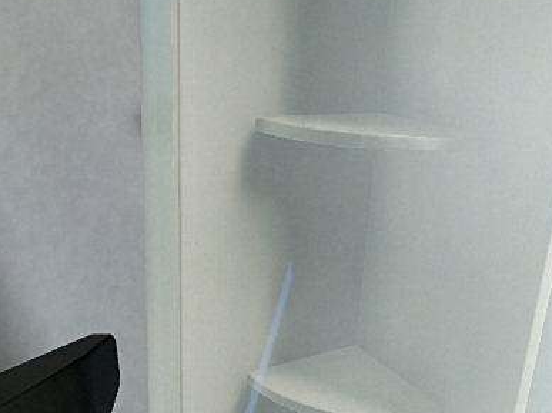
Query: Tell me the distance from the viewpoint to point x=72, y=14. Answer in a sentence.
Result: From the viewpoint of this photo, point x=72, y=14 is 23.2 cm away.
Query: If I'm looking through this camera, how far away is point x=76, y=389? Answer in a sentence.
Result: Measured from the camera, point x=76, y=389 is 9.2 cm away.
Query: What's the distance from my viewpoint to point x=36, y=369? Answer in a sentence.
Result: The camera sees point x=36, y=369 at a depth of 8.9 cm.
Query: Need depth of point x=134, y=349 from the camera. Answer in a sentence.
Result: From the viewpoint of this photo, point x=134, y=349 is 20.6 cm away.
